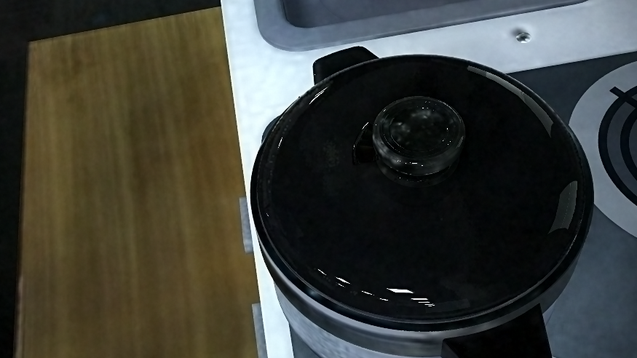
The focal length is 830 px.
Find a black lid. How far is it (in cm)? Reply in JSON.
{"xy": [406, 207], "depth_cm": 27.9}
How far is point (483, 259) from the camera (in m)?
0.27
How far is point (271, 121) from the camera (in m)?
0.41
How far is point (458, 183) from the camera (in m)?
0.28
